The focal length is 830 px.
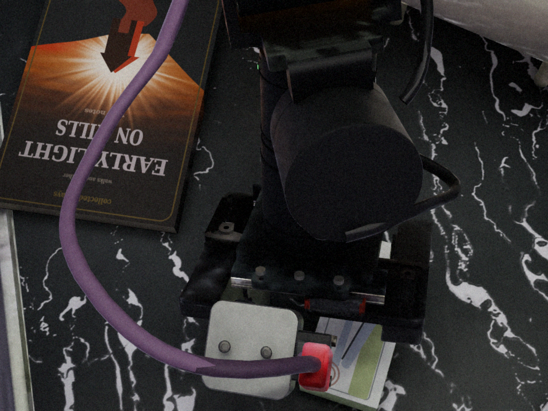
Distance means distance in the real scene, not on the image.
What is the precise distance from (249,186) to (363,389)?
178 millimetres

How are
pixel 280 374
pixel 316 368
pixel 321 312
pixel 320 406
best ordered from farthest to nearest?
1. pixel 320 406
2. pixel 321 312
3. pixel 316 368
4. pixel 280 374

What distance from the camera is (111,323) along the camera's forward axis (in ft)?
1.023

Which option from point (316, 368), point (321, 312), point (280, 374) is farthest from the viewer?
point (321, 312)

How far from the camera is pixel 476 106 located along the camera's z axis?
0.639m

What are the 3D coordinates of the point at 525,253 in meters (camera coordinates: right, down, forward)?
(0.182, 0.035, 0.597)

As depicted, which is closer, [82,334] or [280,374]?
[280,374]

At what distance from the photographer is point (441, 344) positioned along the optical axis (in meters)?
0.577

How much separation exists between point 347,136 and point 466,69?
1.179ft

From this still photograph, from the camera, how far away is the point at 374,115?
0.329 m

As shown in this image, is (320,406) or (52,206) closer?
(320,406)

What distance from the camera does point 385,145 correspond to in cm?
32.7

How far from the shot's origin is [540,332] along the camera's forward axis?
0.577m

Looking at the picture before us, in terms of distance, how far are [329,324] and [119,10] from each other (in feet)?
1.007

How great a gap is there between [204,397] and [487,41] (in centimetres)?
35.3

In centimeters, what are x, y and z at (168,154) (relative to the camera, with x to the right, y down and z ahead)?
(-7.9, -3.8, 61.9)

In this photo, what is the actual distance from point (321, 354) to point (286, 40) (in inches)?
5.38

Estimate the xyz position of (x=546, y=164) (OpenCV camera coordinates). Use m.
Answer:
(0.204, -0.031, 0.620)

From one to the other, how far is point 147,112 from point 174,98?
0.90 inches

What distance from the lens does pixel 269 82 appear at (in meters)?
0.391

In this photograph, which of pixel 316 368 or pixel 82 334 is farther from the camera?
pixel 82 334

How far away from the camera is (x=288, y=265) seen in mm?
425

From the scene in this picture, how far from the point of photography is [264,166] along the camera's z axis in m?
0.424
